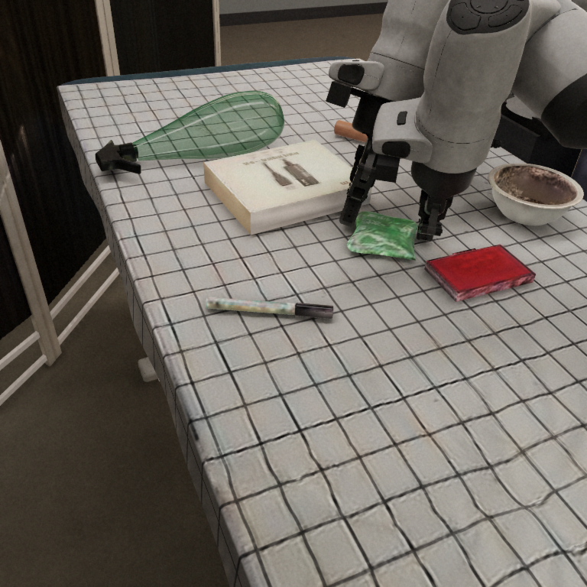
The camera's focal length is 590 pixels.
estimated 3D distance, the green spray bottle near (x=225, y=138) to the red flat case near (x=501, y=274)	47.6 cm
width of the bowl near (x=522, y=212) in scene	11.8 cm
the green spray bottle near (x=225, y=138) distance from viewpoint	93.6 cm
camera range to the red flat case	74.3 cm
